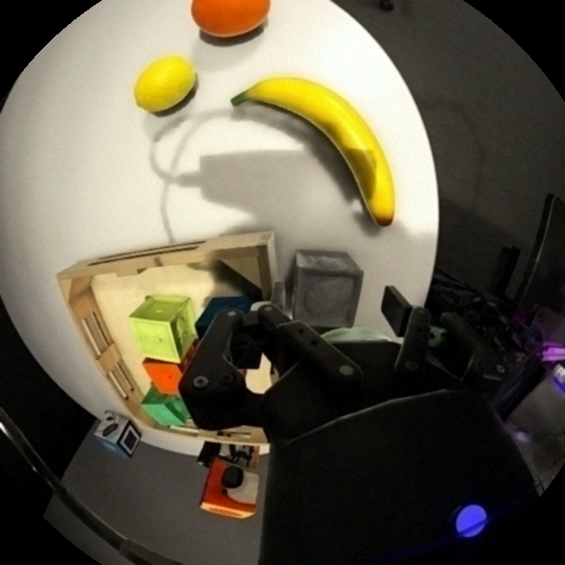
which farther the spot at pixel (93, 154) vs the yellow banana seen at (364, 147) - The spot at pixel (93, 154).
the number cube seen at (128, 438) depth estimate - 36.7 centimeters.
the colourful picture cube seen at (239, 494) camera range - 22.9 centimeters.
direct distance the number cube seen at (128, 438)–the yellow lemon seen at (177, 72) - 65.2 centimeters.
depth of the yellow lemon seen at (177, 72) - 12.2 centimeters.
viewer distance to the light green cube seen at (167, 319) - 21.1 centimeters.
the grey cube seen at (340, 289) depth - 18.2 centimeters.
